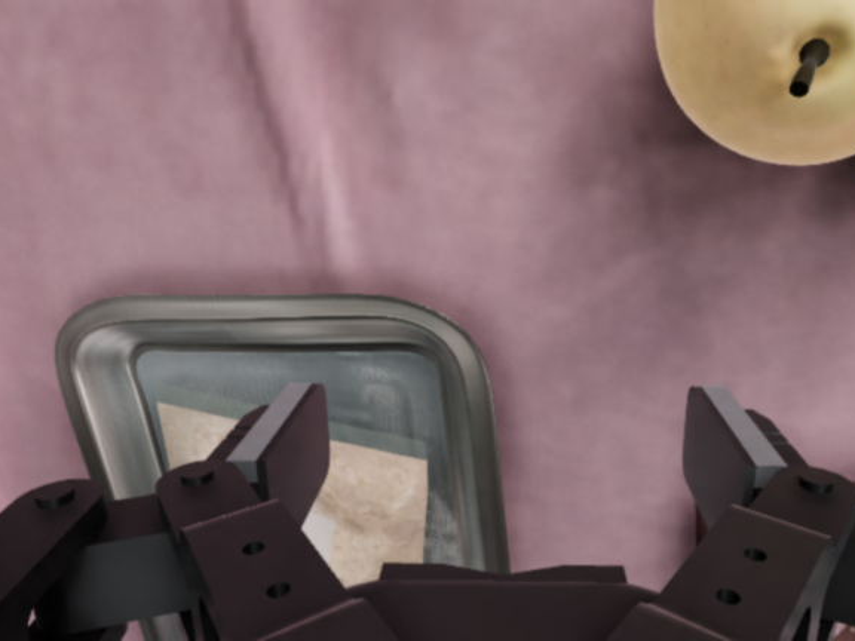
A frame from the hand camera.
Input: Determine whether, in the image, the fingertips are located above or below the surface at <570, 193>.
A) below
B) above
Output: A)
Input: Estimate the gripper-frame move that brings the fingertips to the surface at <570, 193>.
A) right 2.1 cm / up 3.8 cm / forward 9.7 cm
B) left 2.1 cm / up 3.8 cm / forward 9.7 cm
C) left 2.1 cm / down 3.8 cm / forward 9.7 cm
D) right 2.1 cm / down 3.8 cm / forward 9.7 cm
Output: A)
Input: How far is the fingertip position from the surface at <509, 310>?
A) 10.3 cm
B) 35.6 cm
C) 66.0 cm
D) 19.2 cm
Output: A)
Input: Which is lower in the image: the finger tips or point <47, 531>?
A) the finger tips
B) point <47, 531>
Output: B)
